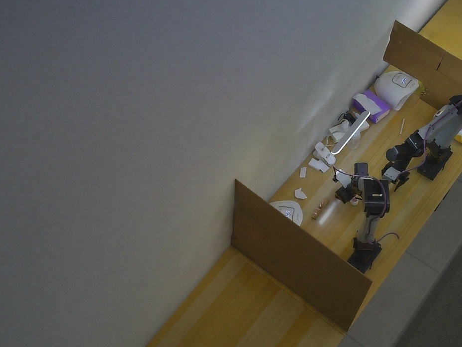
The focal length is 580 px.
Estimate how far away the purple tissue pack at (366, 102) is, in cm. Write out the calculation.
Actual size ≈ 17.8 cm
Edges: (356, 94), (384, 117)
Size in pixels = √((384 − 356)² + (117 − 94)²) = 36 px
Distance from the camera = focal length × actual size / size in pixels = 580 × 17.8 / 36 = 286.8 cm
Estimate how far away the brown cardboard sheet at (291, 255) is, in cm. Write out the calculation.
Actual size ≈ 59.6 cm
Edges: (233, 211), (360, 306)
Size in pixels = √((360 − 233)² + (306 − 211)²) = 159 px
Distance from the camera = focal length × actual size / size in pixels = 580 × 59.6 / 159 = 217.4 cm
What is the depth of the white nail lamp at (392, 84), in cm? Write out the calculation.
Actual size ≈ 17.3 cm
Edges: (381, 75), (408, 97)
Size in pixels = √((408 − 381)² + (97 − 75)²) = 35 px
Distance from the camera = focal length × actual size / size in pixels = 580 × 17.3 / 35 = 286.7 cm
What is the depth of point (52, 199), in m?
1.288
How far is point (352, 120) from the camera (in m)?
2.800
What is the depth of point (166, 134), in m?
1.550
